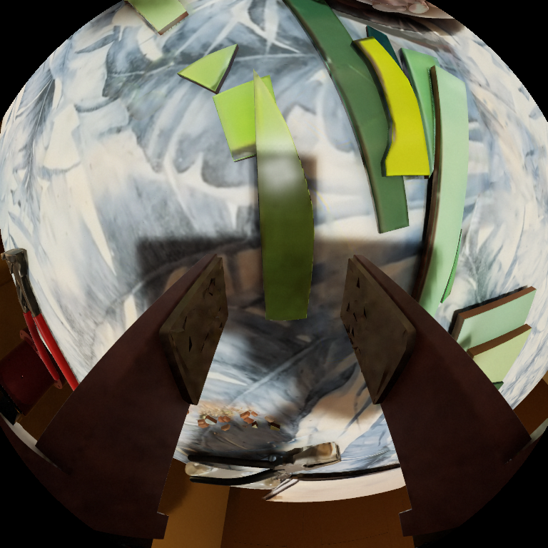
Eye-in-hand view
Weighing the white board at (346,484) against the red handled cutters at (33,302) for camera distance, the nearer is the red handled cutters.
The Euclidean distance from the white board at (346,484) to the surface at (87,263) measures 40.6 cm.
The depth of the surface at (448,217) is 7.9 cm.
The green long curved strip at (282,285) and the dark green tile strip at (341,63) sit about 11.0 cm from each other.
The black handled silver pliers at (317,458) is at a depth of 14.7 cm.
From the yellow-green tile strip at (399,95) to the black handled silver pliers at (317,458) it is 26.6 cm.
Measured from the camera, the green long curved strip at (282,285) is 9.7 cm away.
The red handled cutters at (33,302) and the mint tile strip at (430,266) are 31.8 cm apart.
